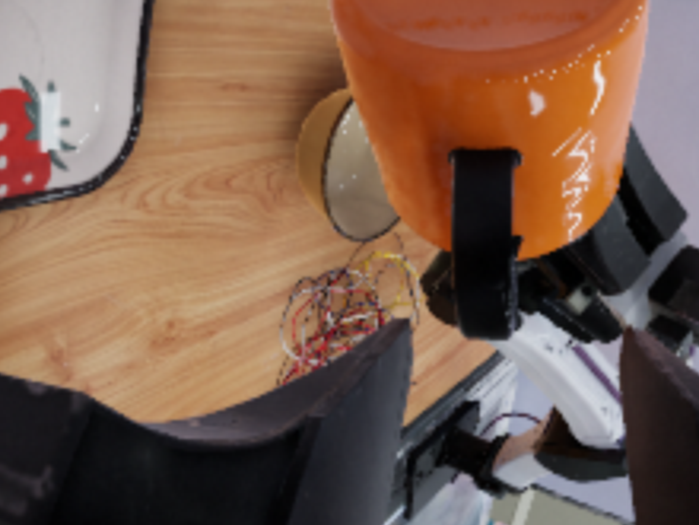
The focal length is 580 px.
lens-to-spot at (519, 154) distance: 0.13 m
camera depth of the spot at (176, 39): 0.34 m
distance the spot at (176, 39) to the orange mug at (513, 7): 0.28 m
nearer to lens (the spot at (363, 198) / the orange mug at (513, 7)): The orange mug at (513, 7)
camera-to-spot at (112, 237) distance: 0.35 m
